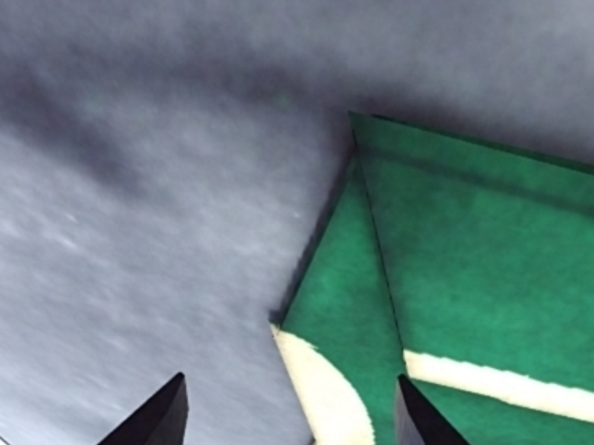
- Robot, how far forward along the gripper's pointing direction is the spot at (x=102, y=101) from your fingertips in inches? Digits only.
= 1.2
- How far left or right of the fingertips is the spot at (x=102, y=101) in inches? Digits only. Count right as positive.
= -1.6
- Must the jaws be moved left so they line up with the spot at (x=389, y=416)? (Y/N)
= N
- lateral/vertical alignment correction for the spot at (x=380, y=277)
Measure in inches. Digits only. Count right and up as positive.
= (0.9, 0.8)
- What forward advance puts the fingertips level with the spot at (x=389, y=416) in inches? Digits only.
= 1.6
